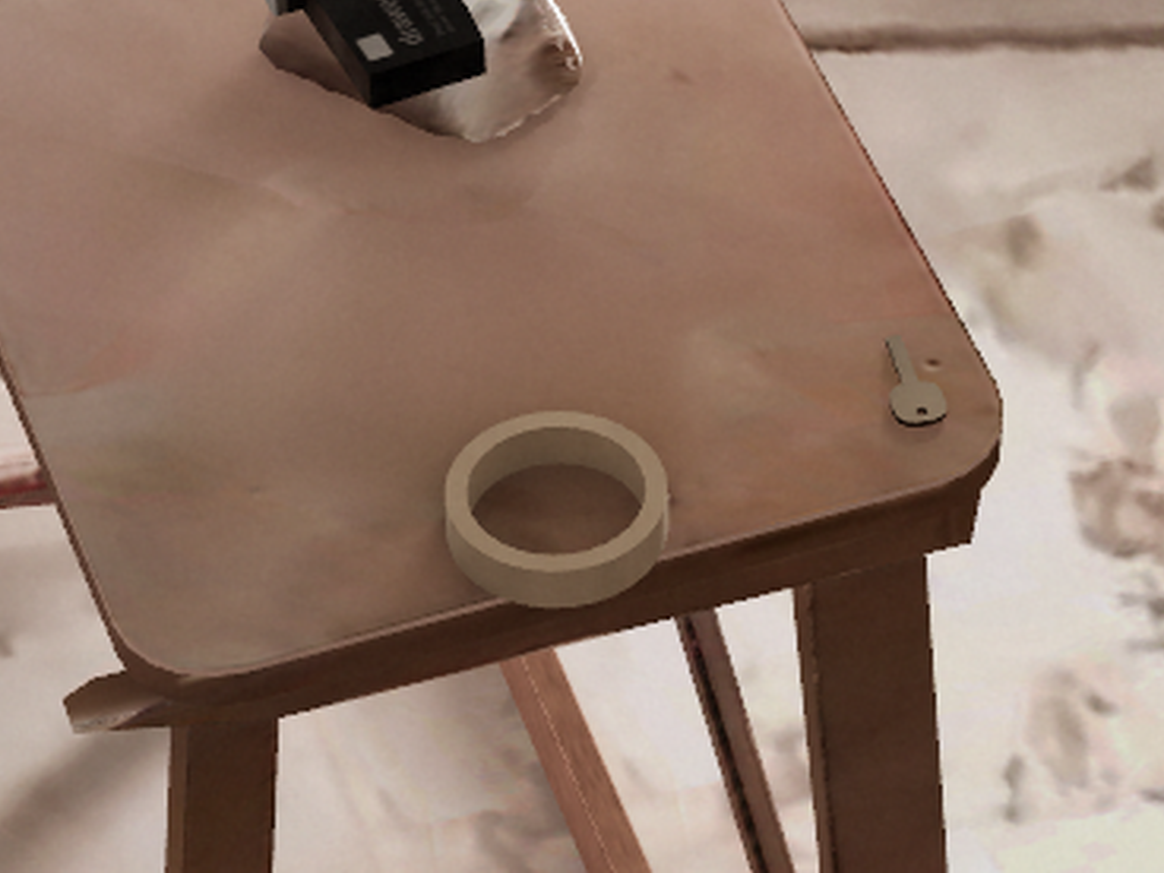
Input: Depth of the cream masking tape roll from the viewer?
Output: 2.07 metres
Input: In the real world, how wide is the cream masking tape roll?
Output: 0.09 metres
